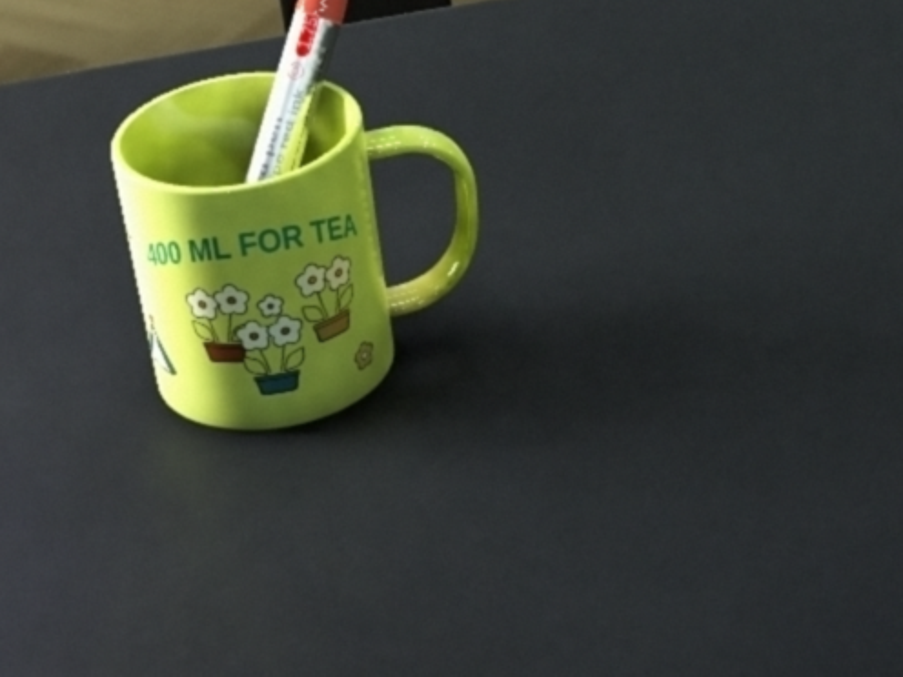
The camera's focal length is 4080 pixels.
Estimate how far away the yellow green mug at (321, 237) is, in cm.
141.1
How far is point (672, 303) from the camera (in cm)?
142.6
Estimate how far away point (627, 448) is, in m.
1.347
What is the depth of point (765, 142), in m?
1.519
